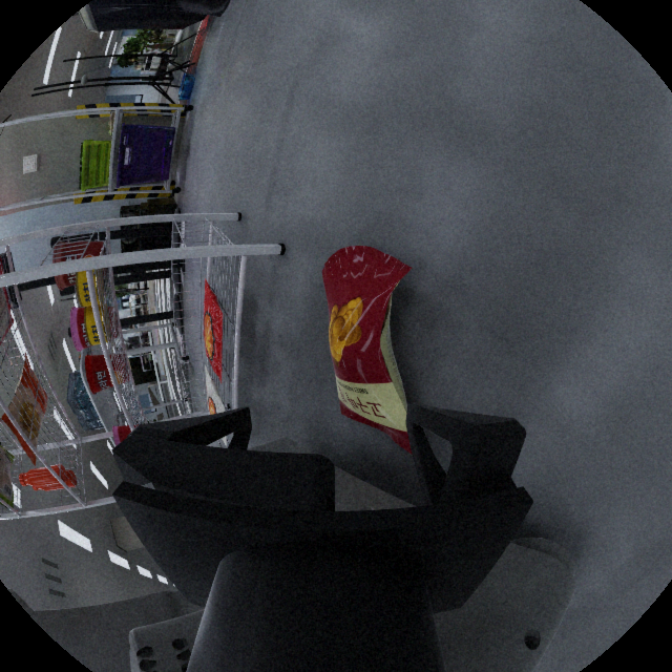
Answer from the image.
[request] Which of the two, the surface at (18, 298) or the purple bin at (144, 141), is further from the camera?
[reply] I'd go with the purple bin at (144, 141).
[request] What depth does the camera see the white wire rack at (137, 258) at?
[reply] 332 mm, roughly.
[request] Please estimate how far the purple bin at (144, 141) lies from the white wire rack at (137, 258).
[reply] It's about 1330 mm.
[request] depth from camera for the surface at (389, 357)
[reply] 272 mm or so.
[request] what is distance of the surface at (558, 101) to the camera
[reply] I'd estimate 121 mm.
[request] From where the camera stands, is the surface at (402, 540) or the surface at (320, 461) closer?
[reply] I'd say the surface at (402, 540).
